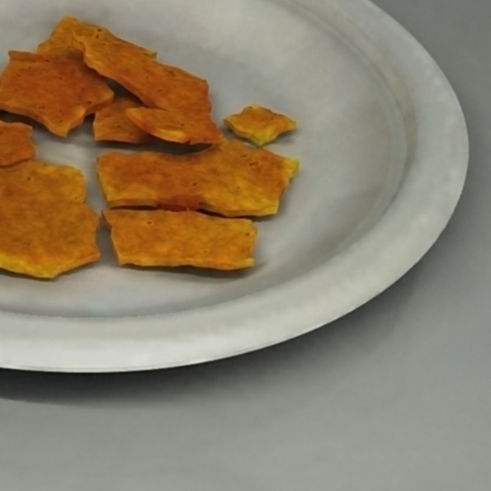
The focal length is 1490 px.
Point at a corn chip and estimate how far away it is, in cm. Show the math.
Location: (43, 101)
Endpoints: (0, 75), (100, 108)
Span in pixels = √((100 - 0)² + (108 - 75)²) = 105 px
Actual span ≈ 2.1 cm
Distance = focal length · actual span / span in pixels = 1490 · 2.1 / 105 = 29.8 cm
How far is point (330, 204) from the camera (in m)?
0.279
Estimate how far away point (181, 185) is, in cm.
28.0
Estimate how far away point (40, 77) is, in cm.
29.9
